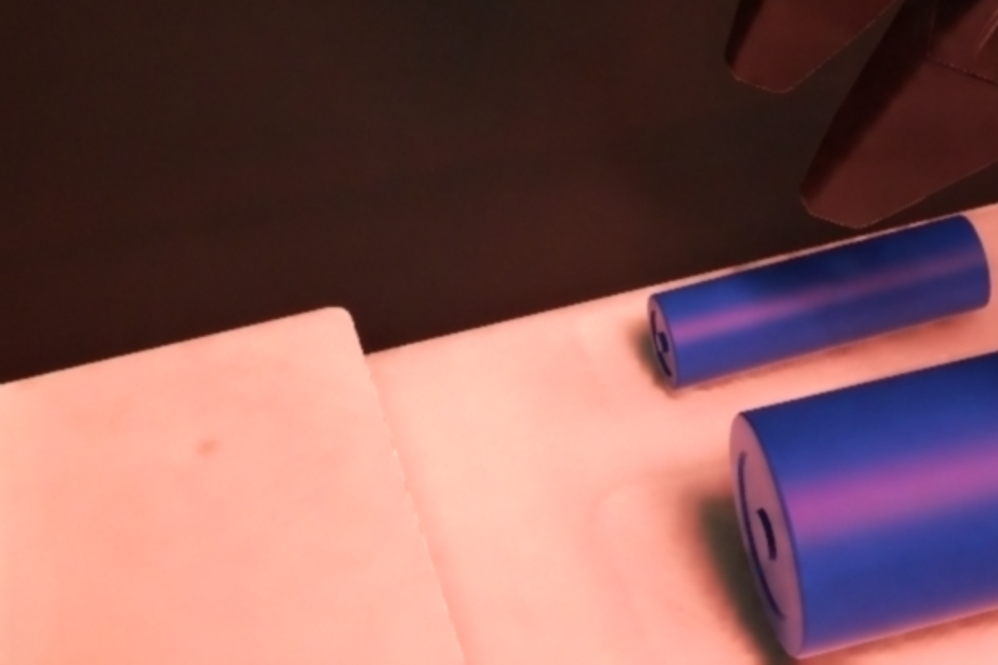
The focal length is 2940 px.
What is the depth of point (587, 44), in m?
0.512
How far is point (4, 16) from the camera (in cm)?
52.5
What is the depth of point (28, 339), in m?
0.461
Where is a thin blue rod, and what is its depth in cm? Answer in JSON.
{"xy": [765, 295], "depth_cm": 43.2}
